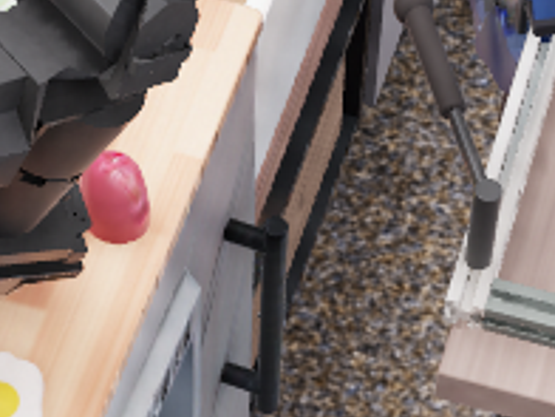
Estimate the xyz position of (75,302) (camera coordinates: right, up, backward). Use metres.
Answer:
(-0.102, -0.047, -1.353)

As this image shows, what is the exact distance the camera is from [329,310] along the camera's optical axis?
1.99 metres

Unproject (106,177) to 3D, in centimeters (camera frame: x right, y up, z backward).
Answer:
(-8.6, 1.6, -134.4)

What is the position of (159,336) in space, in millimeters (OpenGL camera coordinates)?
(-64, -69, -1462)

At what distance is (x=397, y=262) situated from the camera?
2.01 m

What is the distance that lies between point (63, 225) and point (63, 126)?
0.11 metres

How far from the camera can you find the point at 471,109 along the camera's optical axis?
2.09m

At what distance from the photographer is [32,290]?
4.449ft

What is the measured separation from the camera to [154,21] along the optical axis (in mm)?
1108

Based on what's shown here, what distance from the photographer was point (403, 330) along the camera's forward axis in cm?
197.6

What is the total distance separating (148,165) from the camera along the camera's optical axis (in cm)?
140.2

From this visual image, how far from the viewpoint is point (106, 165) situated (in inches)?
52.97

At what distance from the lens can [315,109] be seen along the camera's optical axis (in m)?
1.86
